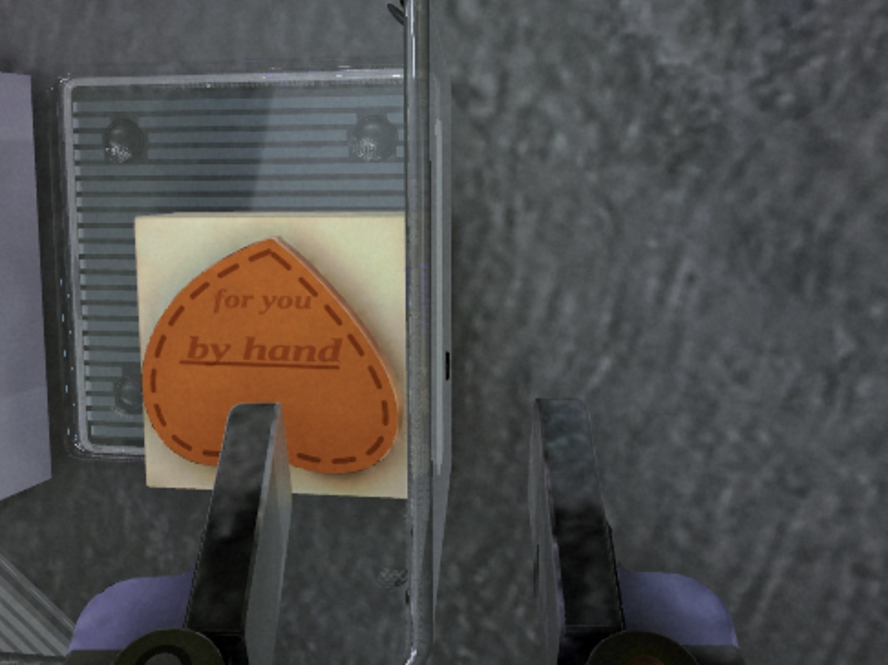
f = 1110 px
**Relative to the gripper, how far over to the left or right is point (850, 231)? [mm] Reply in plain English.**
Should be 79 millimeters to the right.

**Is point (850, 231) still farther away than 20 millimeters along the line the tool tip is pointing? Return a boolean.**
true

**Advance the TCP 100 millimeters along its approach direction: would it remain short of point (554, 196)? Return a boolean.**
false

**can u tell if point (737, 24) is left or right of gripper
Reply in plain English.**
Should be right.

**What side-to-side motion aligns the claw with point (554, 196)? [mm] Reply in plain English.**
That's 27 millimeters to the right.

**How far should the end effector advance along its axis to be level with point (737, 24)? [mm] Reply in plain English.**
Estimated 81 millimeters.

